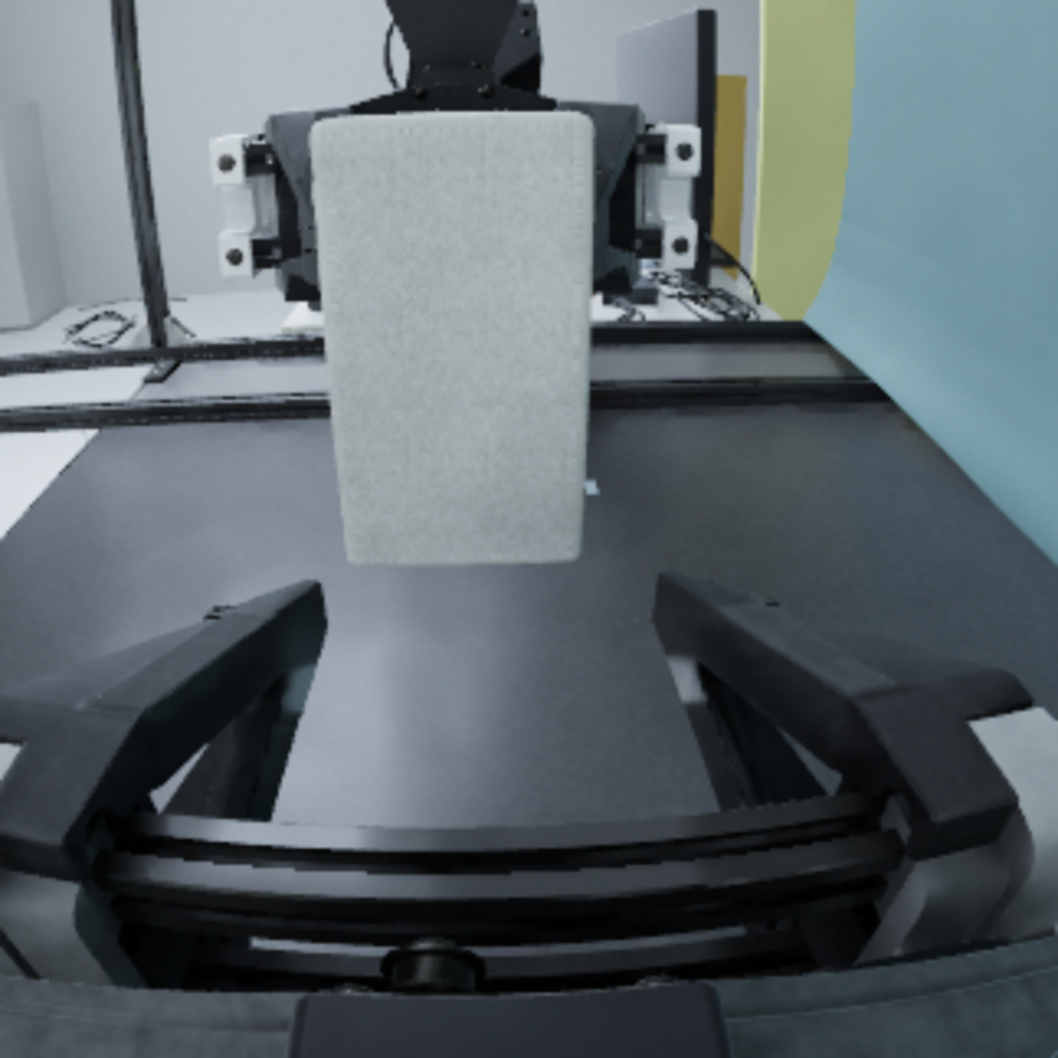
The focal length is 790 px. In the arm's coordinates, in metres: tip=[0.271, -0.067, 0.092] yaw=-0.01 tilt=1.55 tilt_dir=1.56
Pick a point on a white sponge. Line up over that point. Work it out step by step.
White sponge: pixel (450, 453)
Where the gripper would land: (499, 972)
Gap right in the picture ≈ -0.008 m
Gap up in the picture ≈ 0.033 m
Picture right, in the arm's axes = (cos(yaw), sin(yaw)) = (cos(-0.01), sin(-0.01)) = (1.000, -0.010)
Picture up, in the arm's axes = (-sin(yaw), cos(yaw)) = (0.010, 1.000)
Move = gap right × picture right + gap up × picture up = -0.008 × (1.000, -0.010) + 0.033 × (0.010, 1.000) = (-0.008, 0.033) m
Goal = tip + move = (0.271, -0.067) + (-0.008, 0.033) = (0.263, -0.034) m
Distance to move = √((-0.008)² + 0.033²) = 0.034 m
Lined up to begin with (within 0.02 m)? 0.034 ≥ 0.02, so no
